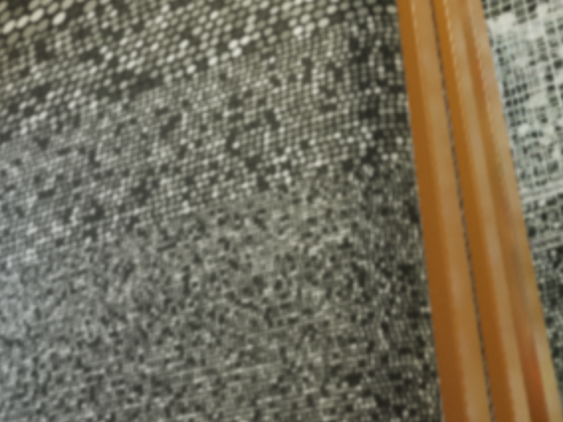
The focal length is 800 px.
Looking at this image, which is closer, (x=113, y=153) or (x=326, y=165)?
(x=326, y=165)

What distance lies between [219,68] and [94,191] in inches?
9.34

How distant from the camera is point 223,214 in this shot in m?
0.990

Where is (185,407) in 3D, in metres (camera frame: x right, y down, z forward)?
(-0.099, 0.205, 0.894)

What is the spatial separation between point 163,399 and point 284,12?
528 mm

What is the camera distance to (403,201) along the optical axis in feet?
2.911

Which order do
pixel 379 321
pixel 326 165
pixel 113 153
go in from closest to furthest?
pixel 379 321, pixel 326 165, pixel 113 153

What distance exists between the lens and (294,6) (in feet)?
3.604

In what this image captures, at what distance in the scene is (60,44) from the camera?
1342 millimetres

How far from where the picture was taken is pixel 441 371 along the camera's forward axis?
0.610 m

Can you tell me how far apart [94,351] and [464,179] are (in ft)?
1.575

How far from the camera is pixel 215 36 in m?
1.153

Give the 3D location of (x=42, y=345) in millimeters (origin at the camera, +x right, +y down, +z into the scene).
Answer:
(-288, 161, 1044)

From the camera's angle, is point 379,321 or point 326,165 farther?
point 326,165

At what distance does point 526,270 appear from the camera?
0.973m

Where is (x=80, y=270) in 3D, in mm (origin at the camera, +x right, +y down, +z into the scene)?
(-253, 73, 1071)

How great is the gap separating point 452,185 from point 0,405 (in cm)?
62.6

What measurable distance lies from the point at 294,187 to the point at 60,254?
0.348m

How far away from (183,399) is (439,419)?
0.283 meters

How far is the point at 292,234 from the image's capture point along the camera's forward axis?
3.029ft

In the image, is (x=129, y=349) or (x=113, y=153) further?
(x=113, y=153)

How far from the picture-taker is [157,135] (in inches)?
43.95

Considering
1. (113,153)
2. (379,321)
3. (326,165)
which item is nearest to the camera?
(379,321)
